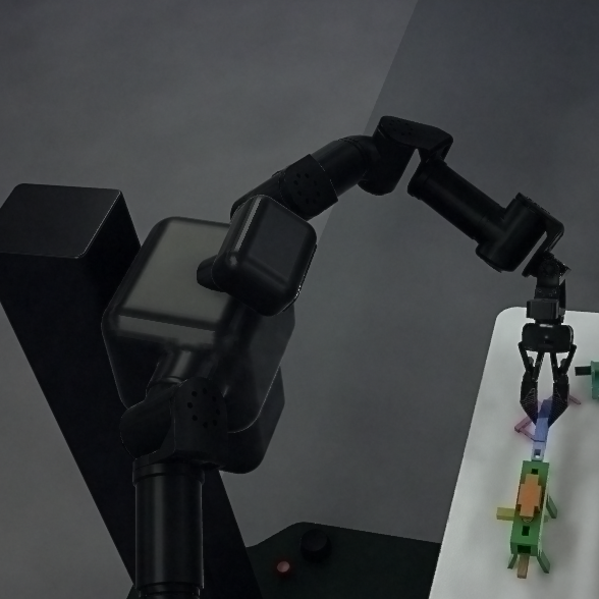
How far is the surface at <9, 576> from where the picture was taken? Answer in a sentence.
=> The z-distance from the camera to the surface at <9, 576> is 3.11 m.
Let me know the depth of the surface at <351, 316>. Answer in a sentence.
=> Along the camera's viewing axis, the surface at <351, 316> is 3.59 m out.
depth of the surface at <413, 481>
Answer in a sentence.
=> The distance from the camera to the surface at <413, 481> comes out to 3.12 m.
